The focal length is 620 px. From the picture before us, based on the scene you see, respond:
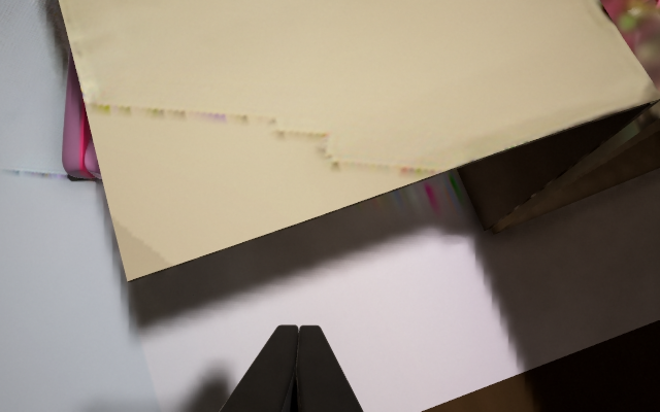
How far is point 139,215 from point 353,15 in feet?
0.237

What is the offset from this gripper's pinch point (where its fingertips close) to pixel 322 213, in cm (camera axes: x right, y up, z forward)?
(0.5, 2.7, 1.8)

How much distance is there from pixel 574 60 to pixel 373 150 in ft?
0.181

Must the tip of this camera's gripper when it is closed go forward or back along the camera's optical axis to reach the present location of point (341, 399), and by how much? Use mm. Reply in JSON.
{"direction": "back", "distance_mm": 26}

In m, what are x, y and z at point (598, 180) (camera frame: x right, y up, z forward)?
(0.104, 0.010, 0.238)

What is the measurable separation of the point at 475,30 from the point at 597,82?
3.2 cm

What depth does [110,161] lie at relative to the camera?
149mm

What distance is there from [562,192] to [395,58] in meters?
0.109

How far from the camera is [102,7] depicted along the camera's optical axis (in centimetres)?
15.8

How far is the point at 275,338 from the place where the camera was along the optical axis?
0.117 meters

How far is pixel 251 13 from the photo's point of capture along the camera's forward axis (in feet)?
0.514

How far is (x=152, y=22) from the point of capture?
15.7 cm

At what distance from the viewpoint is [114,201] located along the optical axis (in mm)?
146

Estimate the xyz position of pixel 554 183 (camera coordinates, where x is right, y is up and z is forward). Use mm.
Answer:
(80, 8, 221)

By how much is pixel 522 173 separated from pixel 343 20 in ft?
0.363

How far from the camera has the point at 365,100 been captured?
0.496 ft

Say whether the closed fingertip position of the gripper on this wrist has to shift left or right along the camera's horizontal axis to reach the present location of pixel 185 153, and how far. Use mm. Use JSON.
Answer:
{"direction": "left", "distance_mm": 28}

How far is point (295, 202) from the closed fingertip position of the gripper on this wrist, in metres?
0.035

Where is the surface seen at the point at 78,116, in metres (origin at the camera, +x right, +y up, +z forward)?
(-0.120, 0.043, 0.295)

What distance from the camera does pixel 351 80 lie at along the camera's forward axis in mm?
152

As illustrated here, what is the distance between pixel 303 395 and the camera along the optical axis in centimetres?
10.2

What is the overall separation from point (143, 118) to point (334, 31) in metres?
0.052
